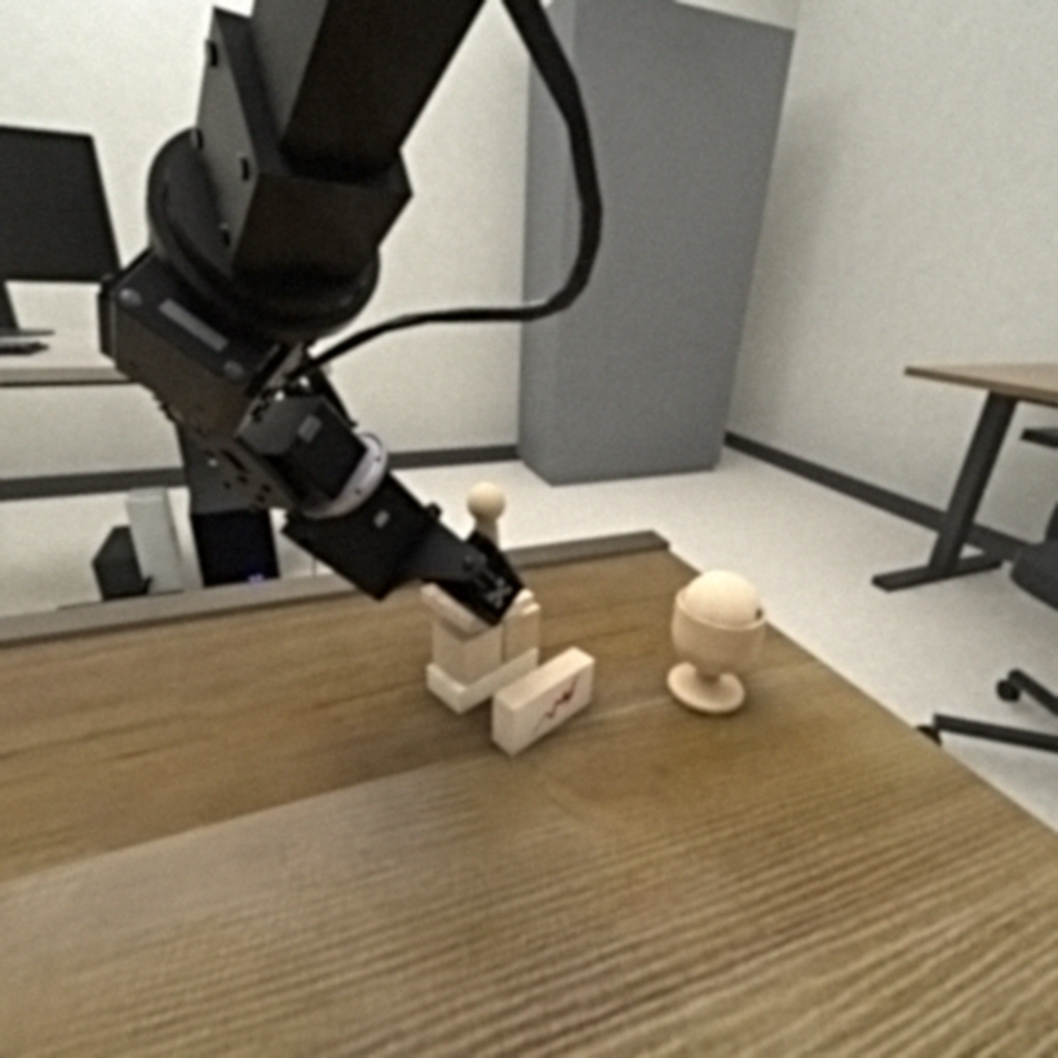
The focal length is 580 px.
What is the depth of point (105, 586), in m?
1.488
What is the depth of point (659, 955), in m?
0.207
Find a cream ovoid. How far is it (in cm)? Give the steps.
Position in the image: (711, 597)
Edge pixels: (687, 586), (761, 611)
Size in the image = sqrt((761 - 687)^2 + (611 - 586)^2) = 78 px
True size ≈ 4.0 cm
Depth = focal length * true size / size in the image = 580 * 4.0 / 78 = 29.7 cm
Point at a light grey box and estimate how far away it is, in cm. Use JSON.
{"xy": [156, 561], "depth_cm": 149.1}
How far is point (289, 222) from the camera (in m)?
0.107
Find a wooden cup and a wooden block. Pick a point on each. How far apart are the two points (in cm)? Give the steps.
Wooden cup: pixel (714, 660), depth ≈ 30.4 cm
Wooden block: pixel (515, 728), depth ≈ 28.4 cm
Offset across the image ≈ 10.8 cm
Depth offset = 30.4 - 28.4 = 2.0 cm
Distance = sqrt(offset across the image^2 + depth offset^2) = sqrt(10.8^2 + 2.0^2) = 11.0 cm
